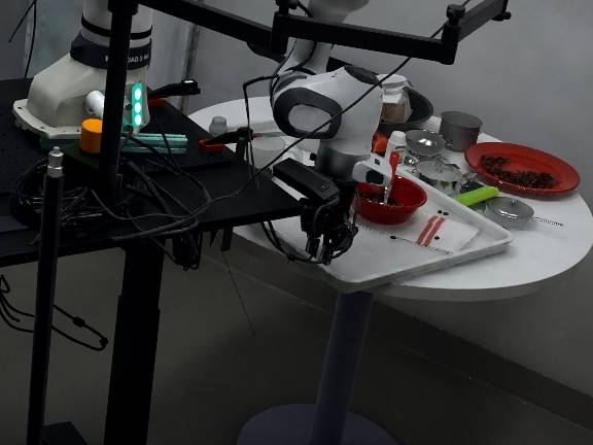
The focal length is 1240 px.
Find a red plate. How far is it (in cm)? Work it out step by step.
Pixel: (541, 160)
Endpoints: (464, 153), (579, 182)
Span in pixels = sqrt((579 - 464)^2 + (182 - 153)^2) = 119 px
True span ≈ 26.0 cm
Distance from the camera = focal length * true span / span in pixels = 1240 * 26.0 / 119 = 270.9 cm
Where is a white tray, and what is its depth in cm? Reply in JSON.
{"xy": [363, 261], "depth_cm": 222.4}
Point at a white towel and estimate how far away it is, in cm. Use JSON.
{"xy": [435, 226], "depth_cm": 240.5}
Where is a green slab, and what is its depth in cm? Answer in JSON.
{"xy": [476, 198], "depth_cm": 251.1}
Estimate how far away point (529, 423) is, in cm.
319.1
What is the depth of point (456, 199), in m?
2.508
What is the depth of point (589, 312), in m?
3.104
